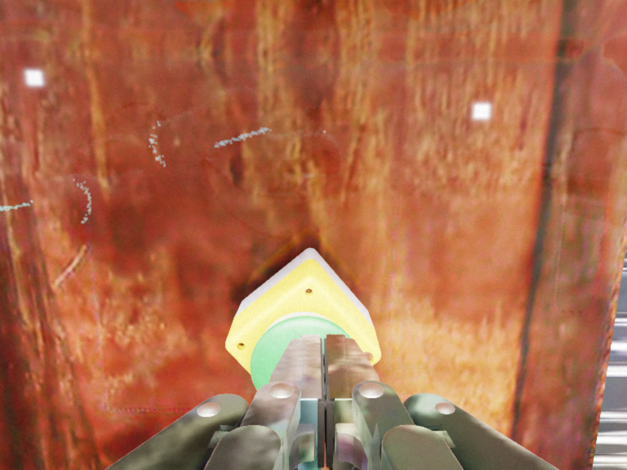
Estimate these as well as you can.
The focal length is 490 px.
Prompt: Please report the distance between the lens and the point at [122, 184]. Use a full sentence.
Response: The point at [122, 184] is at a depth of 33.5 centimeters.

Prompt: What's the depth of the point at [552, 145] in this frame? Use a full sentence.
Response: From the viewpoint of this photo, the point at [552, 145] is 33.0 centimeters away.

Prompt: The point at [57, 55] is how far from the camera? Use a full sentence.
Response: By my estimate, the point at [57, 55] is 31.5 centimeters from the camera.

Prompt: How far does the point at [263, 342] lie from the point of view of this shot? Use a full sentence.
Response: The point at [263, 342] has a depth from the camera of 26.8 centimeters.

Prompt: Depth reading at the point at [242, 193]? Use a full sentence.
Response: The picture puts the point at [242, 193] at a depth of 33.7 centimeters.

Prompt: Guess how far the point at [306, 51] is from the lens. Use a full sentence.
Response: The camera sees the point at [306, 51] at a depth of 31.6 centimeters.

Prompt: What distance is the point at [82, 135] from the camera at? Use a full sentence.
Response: Looking through the camera, the point at [82, 135] is about 32.7 centimeters away.

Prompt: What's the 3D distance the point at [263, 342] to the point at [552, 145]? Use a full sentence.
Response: The distance from the point at [263, 342] to the point at [552, 145] is 23.0 centimeters.

